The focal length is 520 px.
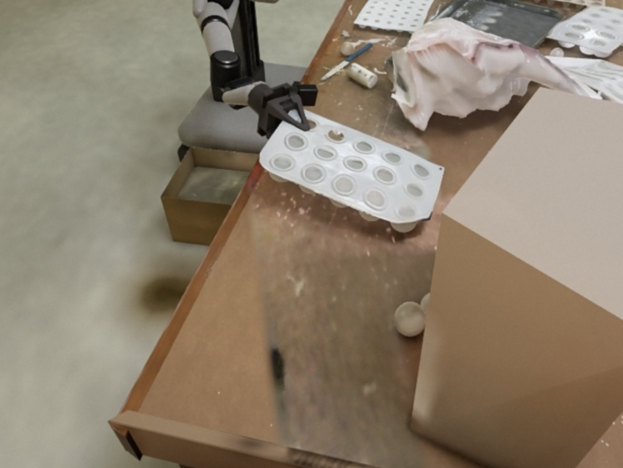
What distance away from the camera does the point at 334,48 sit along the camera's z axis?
1.367 m

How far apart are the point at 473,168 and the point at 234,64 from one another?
520mm

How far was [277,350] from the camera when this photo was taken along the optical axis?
748 mm

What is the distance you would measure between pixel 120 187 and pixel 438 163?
1101 mm

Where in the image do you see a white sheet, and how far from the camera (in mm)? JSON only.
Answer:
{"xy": [395, 15], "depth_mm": 1460}

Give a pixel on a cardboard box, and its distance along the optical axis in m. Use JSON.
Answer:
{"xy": [543, 346], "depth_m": 0.466}

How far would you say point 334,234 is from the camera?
0.900m

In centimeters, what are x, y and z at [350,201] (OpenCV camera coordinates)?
(6.5, -5.4, 85.4)

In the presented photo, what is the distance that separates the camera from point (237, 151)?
1.590m

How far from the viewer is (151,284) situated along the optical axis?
1435 mm

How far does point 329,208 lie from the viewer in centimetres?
94.3

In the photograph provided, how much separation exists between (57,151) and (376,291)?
57.82 inches

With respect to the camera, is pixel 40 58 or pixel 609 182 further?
pixel 40 58

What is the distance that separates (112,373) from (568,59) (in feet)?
4.385

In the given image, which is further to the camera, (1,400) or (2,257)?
(2,257)

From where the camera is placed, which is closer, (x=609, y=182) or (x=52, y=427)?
(x=609, y=182)

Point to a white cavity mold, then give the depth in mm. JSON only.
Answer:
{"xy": [358, 164], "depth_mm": 921}

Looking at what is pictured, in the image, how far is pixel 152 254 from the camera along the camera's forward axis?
1507 mm

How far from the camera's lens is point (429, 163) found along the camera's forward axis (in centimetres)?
96.2

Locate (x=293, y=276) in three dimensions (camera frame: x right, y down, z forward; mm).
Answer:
(-27, 66, 837)
